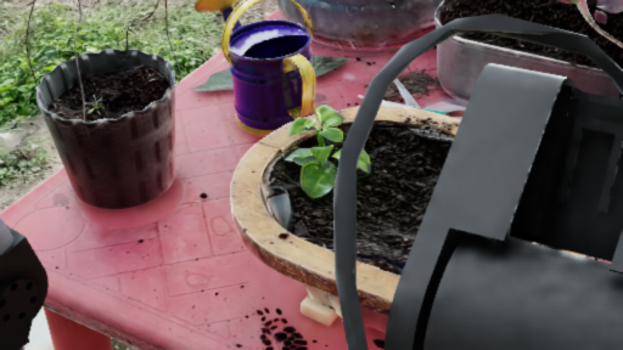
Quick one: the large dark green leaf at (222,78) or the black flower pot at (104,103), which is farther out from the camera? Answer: the large dark green leaf
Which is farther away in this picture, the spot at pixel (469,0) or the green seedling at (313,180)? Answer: the spot at pixel (469,0)
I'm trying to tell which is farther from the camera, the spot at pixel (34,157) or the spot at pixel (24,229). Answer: the spot at pixel (34,157)
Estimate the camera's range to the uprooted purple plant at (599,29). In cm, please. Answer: about 100.3 centimetres
